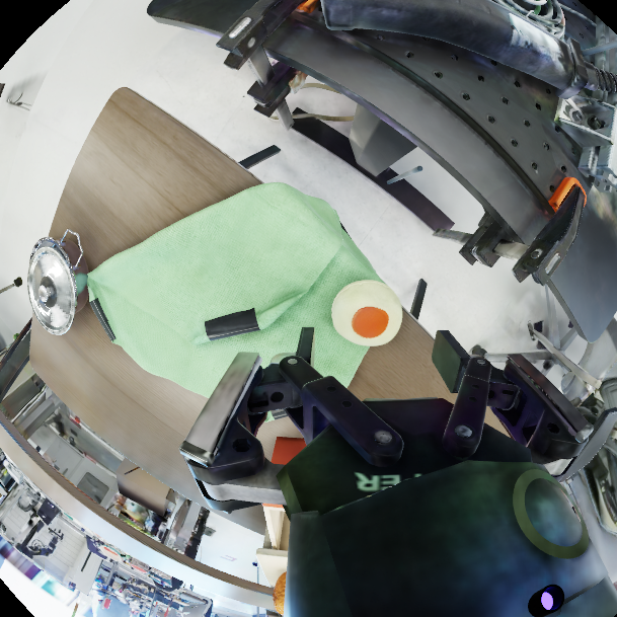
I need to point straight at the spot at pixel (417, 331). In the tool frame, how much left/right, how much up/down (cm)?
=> right 5.1 cm, then down 2.8 cm
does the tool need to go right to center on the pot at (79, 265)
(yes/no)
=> no
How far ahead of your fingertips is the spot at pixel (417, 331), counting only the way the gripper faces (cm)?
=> 6.5 cm
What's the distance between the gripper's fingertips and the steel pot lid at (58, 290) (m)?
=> 0.312 m
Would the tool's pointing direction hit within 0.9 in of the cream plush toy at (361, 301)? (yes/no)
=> yes
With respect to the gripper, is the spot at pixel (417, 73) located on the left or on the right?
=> right
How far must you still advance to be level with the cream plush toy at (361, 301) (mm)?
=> 32 mm
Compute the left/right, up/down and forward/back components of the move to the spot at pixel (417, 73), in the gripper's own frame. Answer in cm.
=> right 3.4 cm, then up 18.3 cm, then forward 3.9 cm
